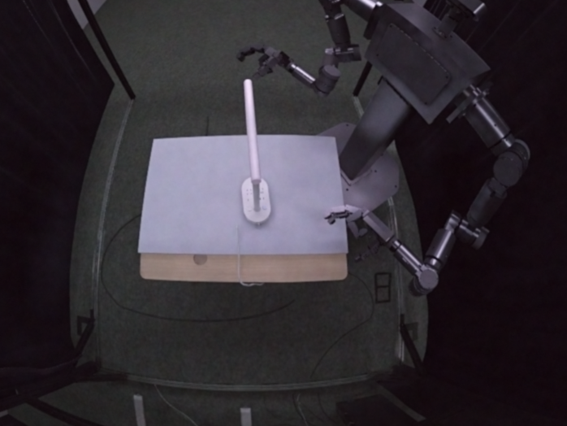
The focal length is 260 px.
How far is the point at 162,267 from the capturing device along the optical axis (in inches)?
34.51

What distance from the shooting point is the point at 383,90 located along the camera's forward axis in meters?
0.770

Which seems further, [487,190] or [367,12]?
[367,12]

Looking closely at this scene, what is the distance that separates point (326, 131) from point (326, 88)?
58.6cm

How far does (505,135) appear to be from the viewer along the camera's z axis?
0.501 metres

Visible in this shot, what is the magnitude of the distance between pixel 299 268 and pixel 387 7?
912 mm

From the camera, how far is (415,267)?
0.649m

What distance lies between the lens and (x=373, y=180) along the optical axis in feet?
4.407

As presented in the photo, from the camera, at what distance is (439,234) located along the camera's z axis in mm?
719

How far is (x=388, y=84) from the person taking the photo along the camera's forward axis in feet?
2.428

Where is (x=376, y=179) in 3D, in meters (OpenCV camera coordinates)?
(0.512, -0.187, 1.347)

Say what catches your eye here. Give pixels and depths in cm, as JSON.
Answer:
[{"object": "white desk lamp", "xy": [257, 207], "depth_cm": 87.8}]

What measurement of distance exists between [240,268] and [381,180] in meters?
0.907

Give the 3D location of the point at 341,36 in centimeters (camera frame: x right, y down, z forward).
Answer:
(22.8, -68.2, 82.0)

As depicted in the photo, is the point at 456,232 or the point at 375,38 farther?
the point at 456,232

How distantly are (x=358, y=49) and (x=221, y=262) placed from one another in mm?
1010

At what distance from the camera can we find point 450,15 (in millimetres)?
433

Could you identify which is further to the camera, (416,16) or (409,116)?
(409,116)
